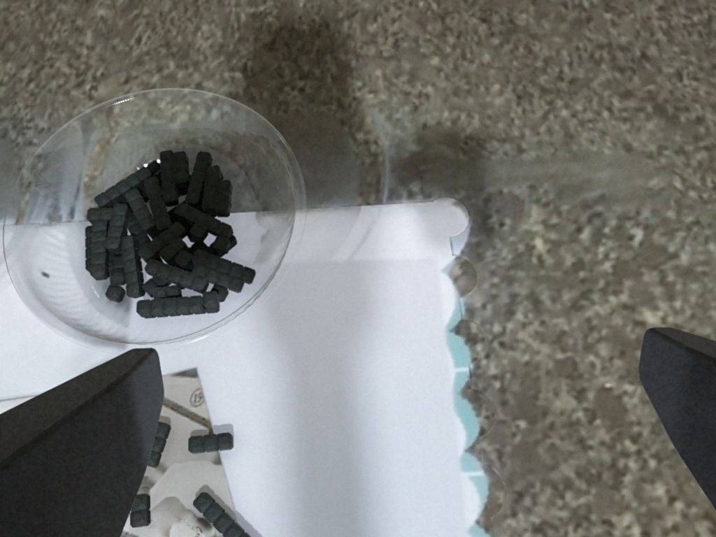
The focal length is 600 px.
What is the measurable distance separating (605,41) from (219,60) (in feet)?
0.935

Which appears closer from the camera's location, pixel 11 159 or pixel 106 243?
pixel 106 243

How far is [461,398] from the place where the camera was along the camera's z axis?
34.3cm

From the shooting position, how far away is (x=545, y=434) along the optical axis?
33.6cm

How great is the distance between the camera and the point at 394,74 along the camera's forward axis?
1.420 ft

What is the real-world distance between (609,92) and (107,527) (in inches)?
17.18

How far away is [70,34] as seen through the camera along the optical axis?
44.4 centimetres

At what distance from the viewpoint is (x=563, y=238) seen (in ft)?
1.259

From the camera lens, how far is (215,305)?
0.348 metres

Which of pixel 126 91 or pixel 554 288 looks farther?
pixel 126 91

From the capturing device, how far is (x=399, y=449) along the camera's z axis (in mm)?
332

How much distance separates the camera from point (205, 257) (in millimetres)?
357

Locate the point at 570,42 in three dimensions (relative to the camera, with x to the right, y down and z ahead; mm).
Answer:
(158, -168, 446)

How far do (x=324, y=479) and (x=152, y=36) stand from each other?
338 mm

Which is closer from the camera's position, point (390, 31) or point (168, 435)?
point (168, 435)

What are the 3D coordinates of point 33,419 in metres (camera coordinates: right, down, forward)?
(-0.041, 0.019, 0.075)

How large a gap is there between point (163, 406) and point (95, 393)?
0.887 ft
